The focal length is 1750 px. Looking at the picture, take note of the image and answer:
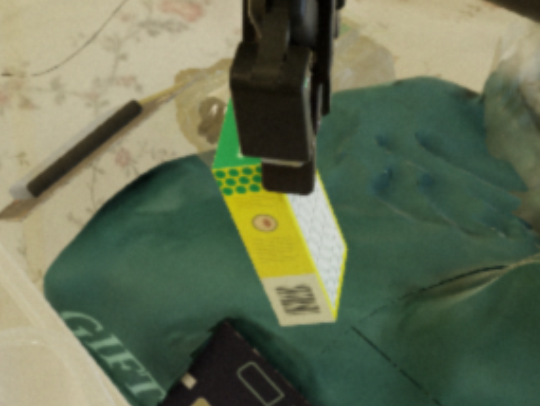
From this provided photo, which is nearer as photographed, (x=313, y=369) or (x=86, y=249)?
(x=313, y=369)

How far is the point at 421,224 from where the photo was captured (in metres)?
0.978

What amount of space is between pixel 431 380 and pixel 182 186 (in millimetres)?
203

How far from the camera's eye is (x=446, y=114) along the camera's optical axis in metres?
1.051

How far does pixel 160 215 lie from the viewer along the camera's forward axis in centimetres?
99.2

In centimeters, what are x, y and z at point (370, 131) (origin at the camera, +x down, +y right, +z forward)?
(-4.1, 5.9, 102.4)

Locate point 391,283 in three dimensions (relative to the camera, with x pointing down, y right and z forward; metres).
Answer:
(0.043, 0.064, 0.925)

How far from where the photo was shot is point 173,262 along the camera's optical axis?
3.181ft

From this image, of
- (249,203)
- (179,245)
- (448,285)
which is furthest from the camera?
(179,245)

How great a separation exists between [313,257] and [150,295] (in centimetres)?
21.9

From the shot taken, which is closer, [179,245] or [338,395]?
[338,395]

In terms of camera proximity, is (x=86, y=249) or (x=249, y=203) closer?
(x=249, y=203)

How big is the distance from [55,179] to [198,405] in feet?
0.551

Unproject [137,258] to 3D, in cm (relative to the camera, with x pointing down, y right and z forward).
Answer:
(3.1, -7.4, 97.6)

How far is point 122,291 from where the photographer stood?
3.189 feet

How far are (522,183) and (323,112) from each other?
292mm

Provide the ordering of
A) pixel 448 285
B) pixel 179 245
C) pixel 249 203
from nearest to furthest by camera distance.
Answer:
pixel 249 203, pixel 448 285, pixel 179 245

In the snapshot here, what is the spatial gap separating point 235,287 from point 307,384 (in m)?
0.067

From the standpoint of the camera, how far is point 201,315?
3.094 feet

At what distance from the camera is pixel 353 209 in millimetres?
988

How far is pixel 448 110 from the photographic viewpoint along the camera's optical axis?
1.055 m

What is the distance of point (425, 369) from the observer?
2.903ft

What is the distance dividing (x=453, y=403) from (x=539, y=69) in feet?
0.808
